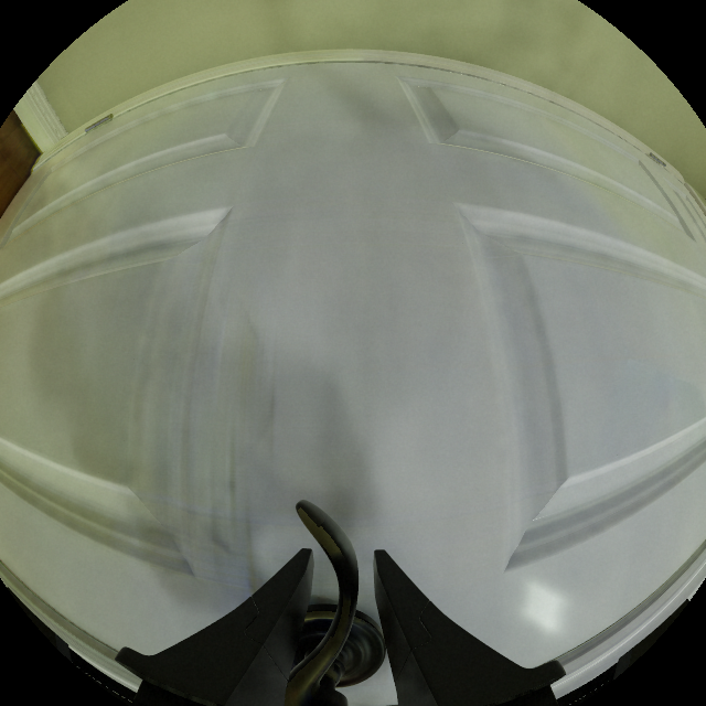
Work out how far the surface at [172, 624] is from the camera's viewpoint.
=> 94 millimeters
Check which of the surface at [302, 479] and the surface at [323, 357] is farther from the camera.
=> the surface at [323, 357]
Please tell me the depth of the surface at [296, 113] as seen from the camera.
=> 249 millimeters
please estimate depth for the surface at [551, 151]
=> 247 millimeters
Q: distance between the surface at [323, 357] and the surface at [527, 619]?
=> 209 millimeters
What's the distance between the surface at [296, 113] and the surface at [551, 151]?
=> 324 millimeters
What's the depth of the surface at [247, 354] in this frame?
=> 152 millimeters
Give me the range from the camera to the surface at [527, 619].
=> 98 millimeters
